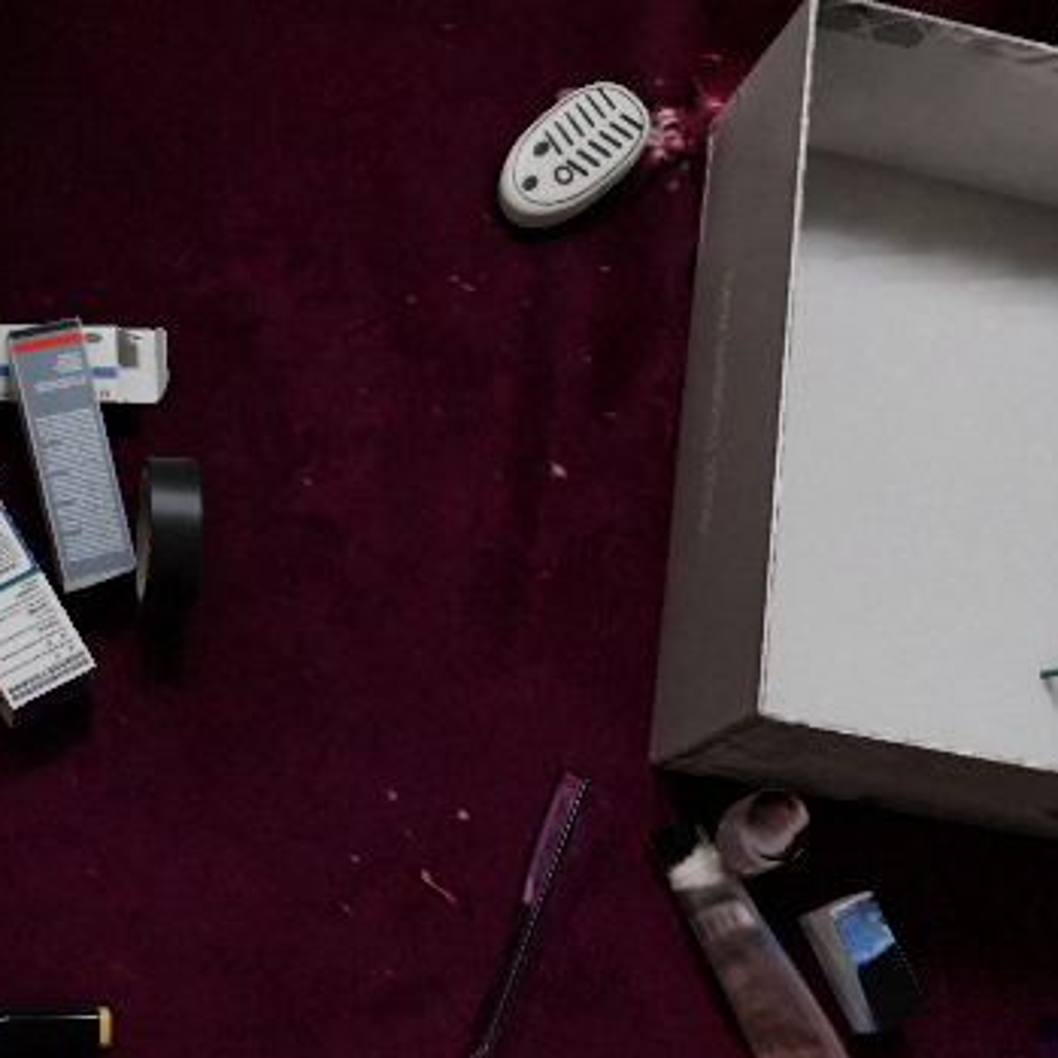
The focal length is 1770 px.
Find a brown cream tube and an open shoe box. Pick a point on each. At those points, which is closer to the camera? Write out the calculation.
Brown cream tube: pixel (738, 953), depth ≈ 65.8 cm
Open shoe box: pixel (1056, 422), depth ≈ 76.2 cm
Comparison: 65.8 < 76.2
Closer to the camera: brown cream tube
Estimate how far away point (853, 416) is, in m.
0.74
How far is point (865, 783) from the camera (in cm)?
66.9
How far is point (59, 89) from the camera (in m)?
0.72
